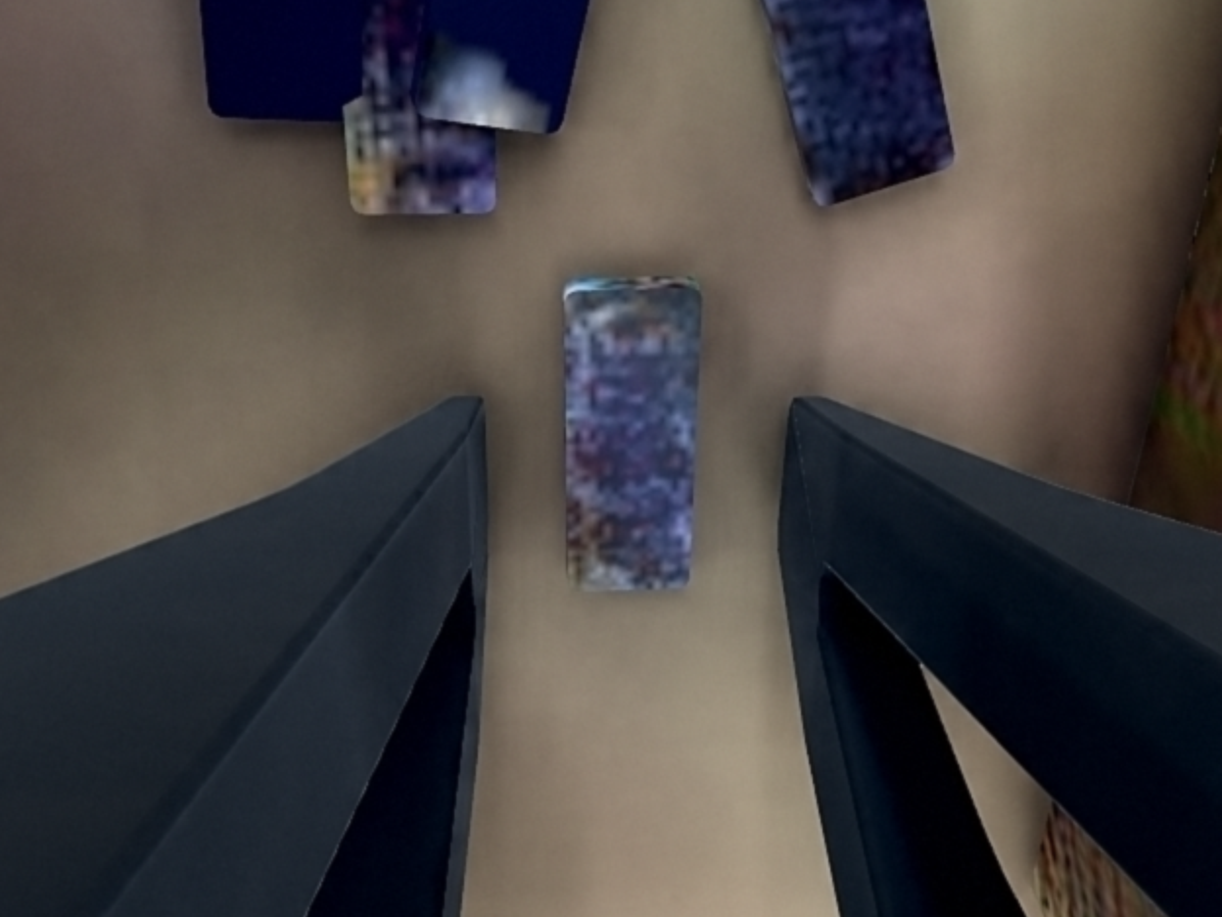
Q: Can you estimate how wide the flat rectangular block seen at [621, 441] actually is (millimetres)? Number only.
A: 10
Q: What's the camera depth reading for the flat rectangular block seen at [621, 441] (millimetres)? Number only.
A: 92
